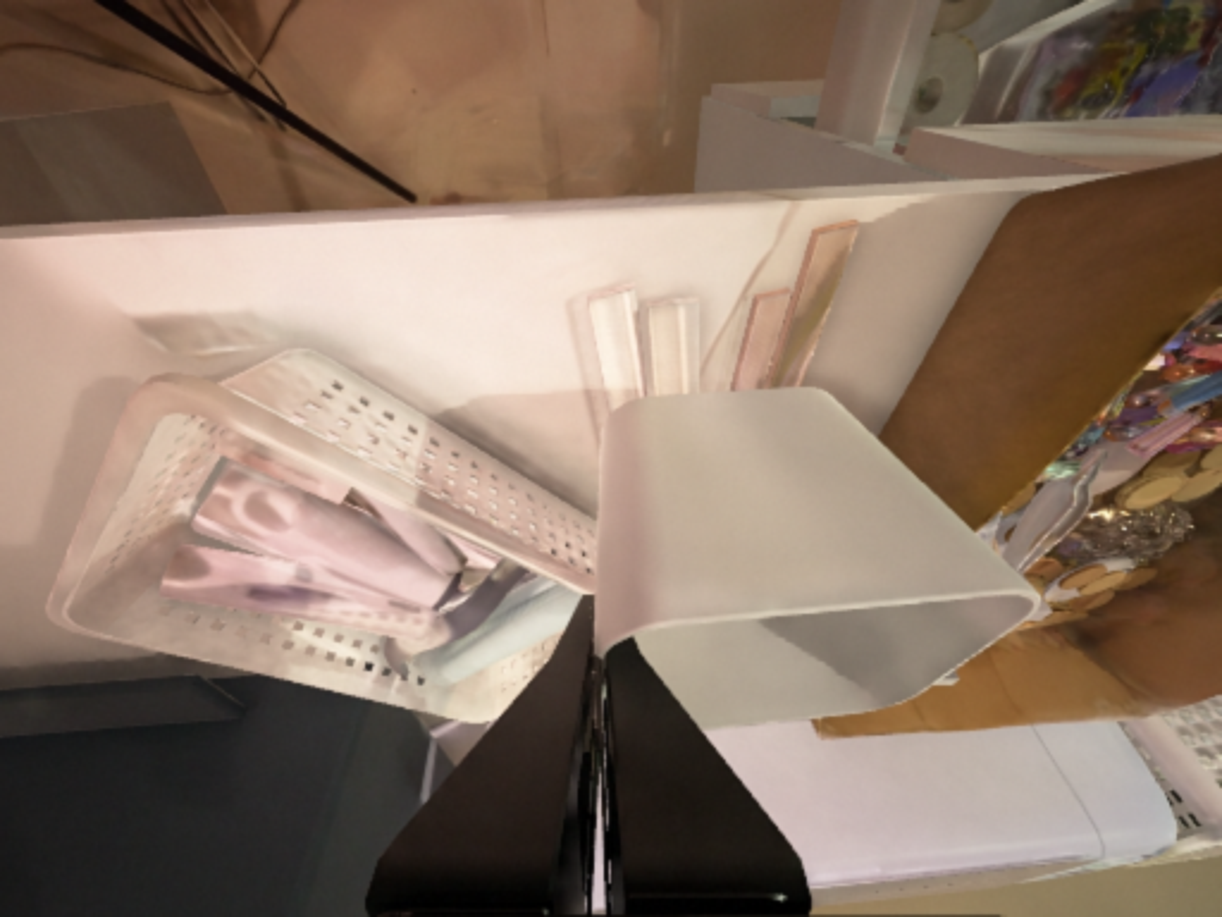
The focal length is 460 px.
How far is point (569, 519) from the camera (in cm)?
23.9
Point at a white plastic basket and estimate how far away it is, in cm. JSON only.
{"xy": [177, 426], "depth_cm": 14.3}
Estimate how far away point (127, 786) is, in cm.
29.7
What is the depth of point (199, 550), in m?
0.21
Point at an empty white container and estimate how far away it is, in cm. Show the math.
Position in the image: (788, 524)
Edges: (596, 567), (985, 544)
Span in pixels = sqrt((985 - 596)^2 + (567 - 544)^2) = 390 px
Actual span ≈ 8.3 cm
Depth = focal length * actual span / span in pixels = 460 * 8.3 / 390 = 9.8 cm
